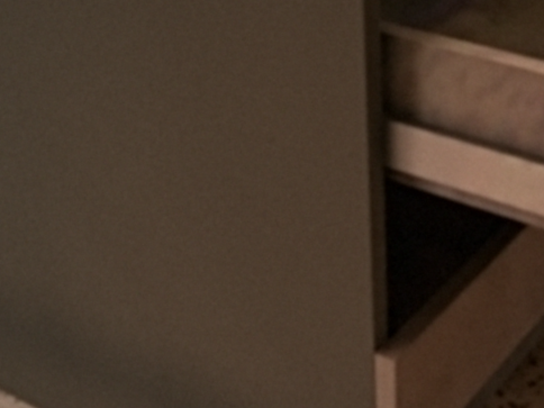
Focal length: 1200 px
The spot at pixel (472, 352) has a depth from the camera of 38.7 inches.
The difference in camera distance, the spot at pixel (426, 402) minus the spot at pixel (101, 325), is -6.0 inches.
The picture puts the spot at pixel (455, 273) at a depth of 37.6 inches.
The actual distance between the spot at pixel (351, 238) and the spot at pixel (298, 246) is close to 2.1 inches.
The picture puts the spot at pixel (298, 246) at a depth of 34.4 inches.
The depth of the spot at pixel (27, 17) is 37.2 inches.
